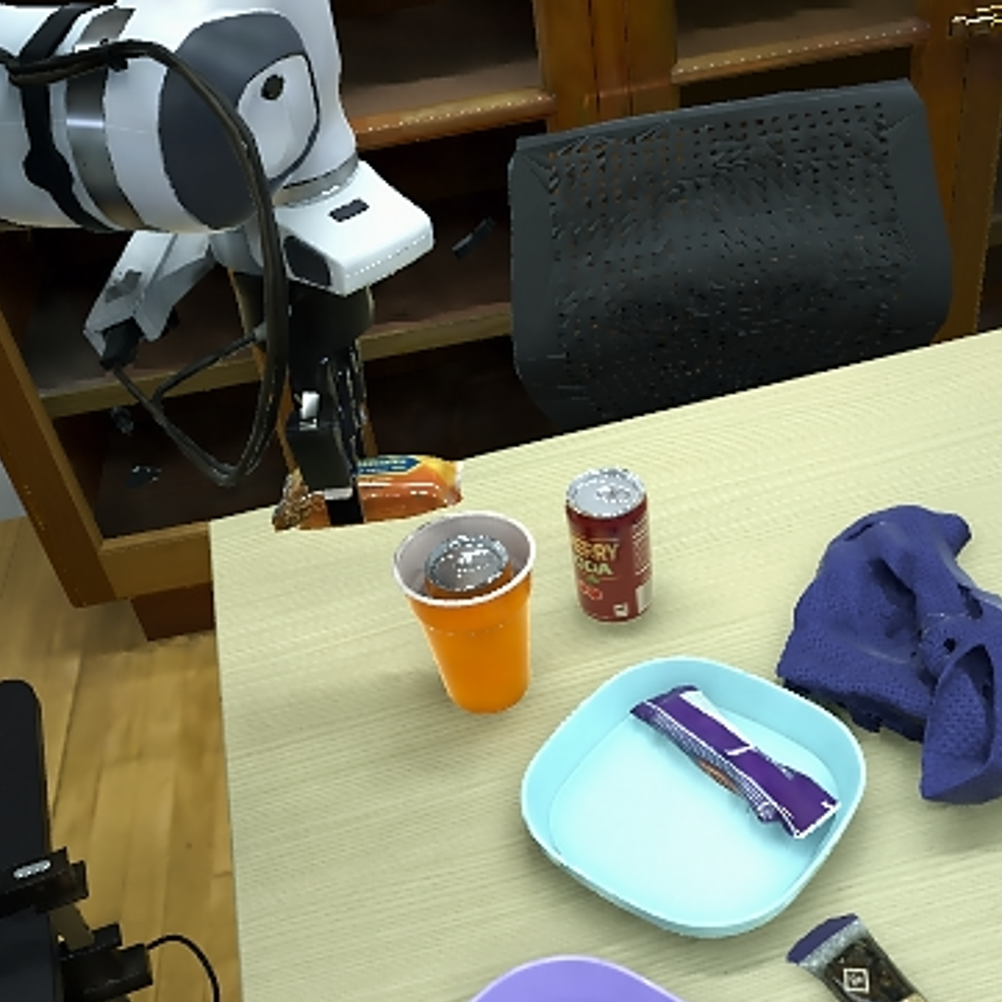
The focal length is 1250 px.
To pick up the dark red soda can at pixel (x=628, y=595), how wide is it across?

I'd estimate 5.7 centimeters.

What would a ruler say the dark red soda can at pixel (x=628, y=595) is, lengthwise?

I make the dark red soda can at pixel (x=628, y=595) about 11.0 centimeters.

